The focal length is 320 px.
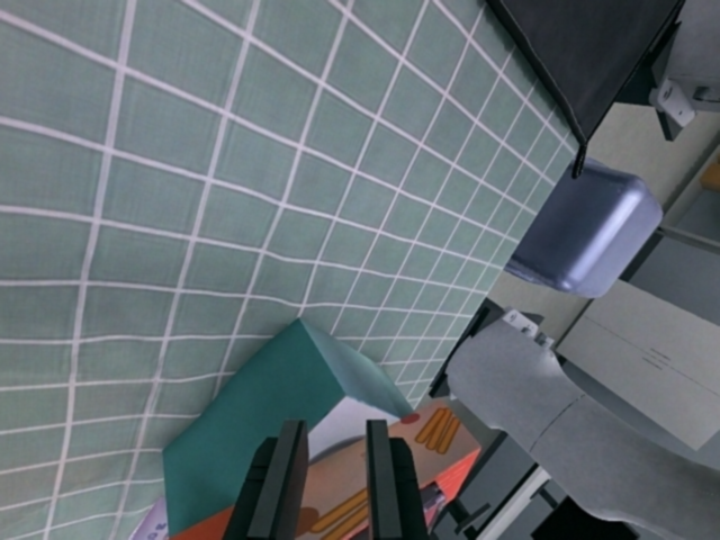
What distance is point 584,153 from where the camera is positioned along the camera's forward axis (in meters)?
0.38

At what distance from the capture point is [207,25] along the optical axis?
0.15 meters

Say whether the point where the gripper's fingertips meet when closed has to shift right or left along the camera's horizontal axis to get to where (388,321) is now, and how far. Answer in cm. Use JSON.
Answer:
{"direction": "right", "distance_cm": 4.0}

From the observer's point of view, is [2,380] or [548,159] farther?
[548,159]

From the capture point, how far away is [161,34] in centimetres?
14.7

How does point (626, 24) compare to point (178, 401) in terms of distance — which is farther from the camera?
point (626, 24)

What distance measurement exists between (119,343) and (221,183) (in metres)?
0.12

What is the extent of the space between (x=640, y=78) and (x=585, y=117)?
154mm

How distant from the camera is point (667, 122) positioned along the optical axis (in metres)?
0.44

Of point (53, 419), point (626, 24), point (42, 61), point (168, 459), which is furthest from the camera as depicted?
point (626, 24)

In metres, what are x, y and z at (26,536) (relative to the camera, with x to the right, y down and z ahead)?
(-0.260, 0.208, 0.248)

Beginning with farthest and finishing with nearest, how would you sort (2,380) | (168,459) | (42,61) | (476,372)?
(476,372) > (168,459) > (2,380) > (42,61)

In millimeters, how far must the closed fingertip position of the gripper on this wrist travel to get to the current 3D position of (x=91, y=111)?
183

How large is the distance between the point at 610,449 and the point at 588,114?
363 millimetres

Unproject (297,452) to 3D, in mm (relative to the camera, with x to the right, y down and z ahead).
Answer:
(-19, 54, 94)

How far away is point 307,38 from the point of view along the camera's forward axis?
0.18 meters

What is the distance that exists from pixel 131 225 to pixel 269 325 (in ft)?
0.41

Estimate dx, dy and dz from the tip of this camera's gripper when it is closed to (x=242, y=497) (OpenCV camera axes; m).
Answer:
(-0.023, -0.001, -0.020)

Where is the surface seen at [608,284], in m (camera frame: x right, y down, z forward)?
(0.469, 0.027, 0.602)

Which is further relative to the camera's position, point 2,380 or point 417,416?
point 417,416

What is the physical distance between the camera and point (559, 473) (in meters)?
0.37

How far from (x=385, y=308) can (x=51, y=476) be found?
0.969 feet

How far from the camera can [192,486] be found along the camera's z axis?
235 mm

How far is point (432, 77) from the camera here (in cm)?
22.8

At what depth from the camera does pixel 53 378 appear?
0.655ft

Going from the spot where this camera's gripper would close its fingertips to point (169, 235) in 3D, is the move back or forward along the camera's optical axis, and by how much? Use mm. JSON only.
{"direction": "forward", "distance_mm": 89}

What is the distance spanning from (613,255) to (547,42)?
0.43 m
